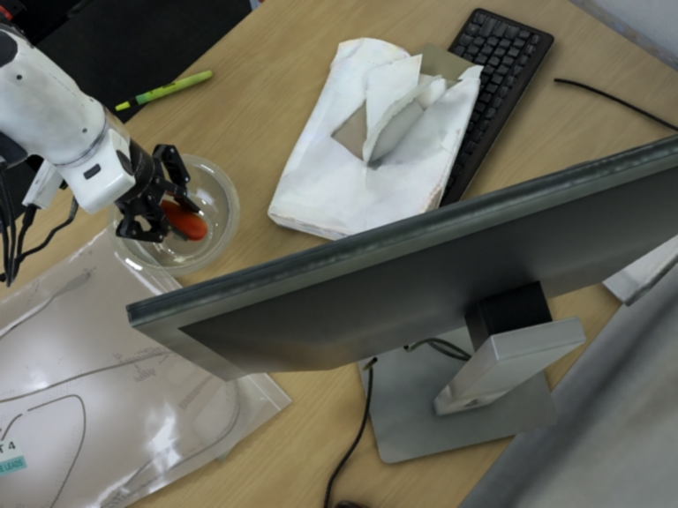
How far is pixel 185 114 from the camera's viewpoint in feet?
3.40

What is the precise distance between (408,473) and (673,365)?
344 millimetres

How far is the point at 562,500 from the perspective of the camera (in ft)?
2.46

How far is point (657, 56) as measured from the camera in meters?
1.10

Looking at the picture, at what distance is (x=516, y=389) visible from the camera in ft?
2.88

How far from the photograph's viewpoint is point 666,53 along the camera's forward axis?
1.09m

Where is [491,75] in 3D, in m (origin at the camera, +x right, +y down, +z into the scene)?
(0.233, -0.273, 1.019)

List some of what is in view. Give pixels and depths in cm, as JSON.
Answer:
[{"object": "yellow-green pen", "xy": [185, 83], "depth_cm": 104.3}, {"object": "black computer monitor", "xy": [366, 295], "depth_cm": 47.1}, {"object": "black cable", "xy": [636, 108], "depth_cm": 101.5}]

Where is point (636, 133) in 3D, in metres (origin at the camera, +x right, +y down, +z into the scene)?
(0.450, -0.182, 1.008)

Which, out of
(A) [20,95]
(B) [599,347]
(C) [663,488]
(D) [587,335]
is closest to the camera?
(C) [663,488]

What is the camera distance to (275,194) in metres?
0.94

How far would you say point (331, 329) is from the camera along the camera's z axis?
0.50 m

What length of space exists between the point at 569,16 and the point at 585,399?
2.034ft

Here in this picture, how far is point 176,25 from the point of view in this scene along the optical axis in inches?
77.13

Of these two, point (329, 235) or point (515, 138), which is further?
point (515, 138)

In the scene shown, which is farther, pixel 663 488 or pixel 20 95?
pixel 20 95

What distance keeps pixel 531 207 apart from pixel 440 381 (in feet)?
1.62

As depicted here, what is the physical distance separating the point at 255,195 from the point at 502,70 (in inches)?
16.64
